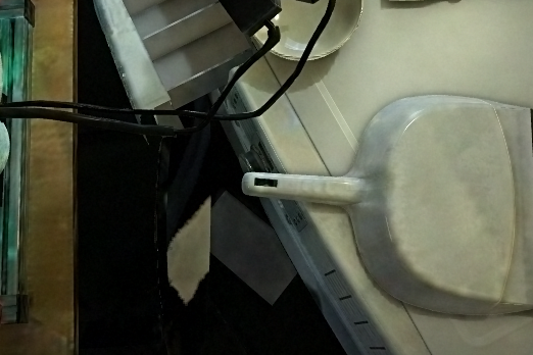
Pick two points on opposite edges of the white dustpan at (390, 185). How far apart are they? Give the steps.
True span ≈ 21.9 cm
Edges: (390, 104), (390, 294)
Span in pixels = 294 - 104 = 190 px
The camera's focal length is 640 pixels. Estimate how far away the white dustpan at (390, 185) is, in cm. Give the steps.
Distance from the camera = focal length · true span / span in pixels = 640 · 21.9 / 190 = 73.8 cm
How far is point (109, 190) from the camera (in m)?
1.83
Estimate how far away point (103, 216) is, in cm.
181.4
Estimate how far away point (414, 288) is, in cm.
68.7
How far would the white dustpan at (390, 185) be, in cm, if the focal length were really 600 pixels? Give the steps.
Distance from the camera = focal length · true span / span in pixels = 600 · 21.9 / 190 = 69.2 cm
